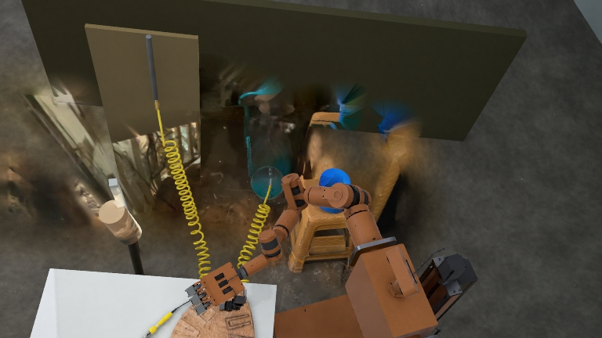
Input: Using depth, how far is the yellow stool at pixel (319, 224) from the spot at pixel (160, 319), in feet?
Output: 3.0
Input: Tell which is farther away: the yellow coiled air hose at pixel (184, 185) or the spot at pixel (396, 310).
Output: yellow coiled air hose at pixel (184, 185)
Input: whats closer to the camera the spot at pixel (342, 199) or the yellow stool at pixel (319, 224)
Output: spot at pixel (342, 199)
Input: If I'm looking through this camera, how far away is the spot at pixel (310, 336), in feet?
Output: 9.2
